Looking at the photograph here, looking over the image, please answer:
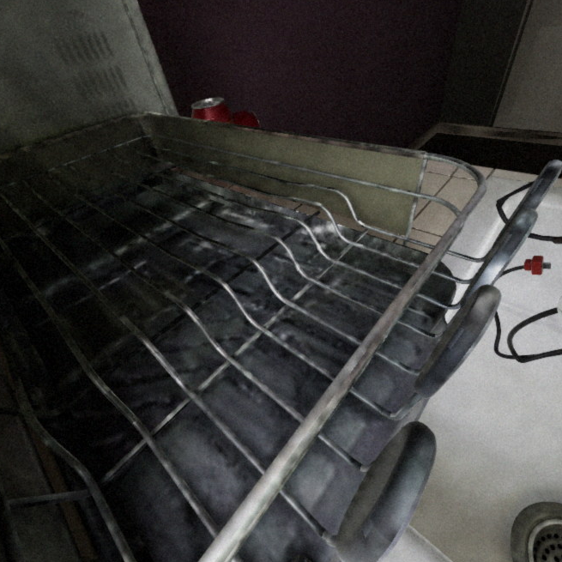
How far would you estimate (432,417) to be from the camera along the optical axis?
377 mm

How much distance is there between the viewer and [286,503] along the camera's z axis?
16.4 centimetres

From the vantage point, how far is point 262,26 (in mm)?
1075

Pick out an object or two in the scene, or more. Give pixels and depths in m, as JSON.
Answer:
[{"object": "wire dish rack", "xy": [266, 435], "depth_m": 0.193}]

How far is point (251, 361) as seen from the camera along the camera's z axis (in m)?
0.236

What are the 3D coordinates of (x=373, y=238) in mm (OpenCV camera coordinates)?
(97, -45, 295)

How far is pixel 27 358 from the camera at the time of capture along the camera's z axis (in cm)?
25.8

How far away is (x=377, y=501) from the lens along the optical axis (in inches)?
2.54

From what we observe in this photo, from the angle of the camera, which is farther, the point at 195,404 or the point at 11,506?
the point at 195,404

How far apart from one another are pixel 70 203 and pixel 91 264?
0.533ft

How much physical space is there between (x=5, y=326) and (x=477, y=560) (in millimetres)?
513

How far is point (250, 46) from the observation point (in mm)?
1072

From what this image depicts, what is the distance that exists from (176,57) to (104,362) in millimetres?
1028

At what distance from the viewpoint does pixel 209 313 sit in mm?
283

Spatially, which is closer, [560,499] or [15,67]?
[560,499]

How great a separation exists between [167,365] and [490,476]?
38.5 cm

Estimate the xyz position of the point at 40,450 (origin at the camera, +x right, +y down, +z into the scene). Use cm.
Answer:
(-16.7, 11.8, 21.1)

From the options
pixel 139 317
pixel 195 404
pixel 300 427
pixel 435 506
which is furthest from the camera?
pixel 435 506
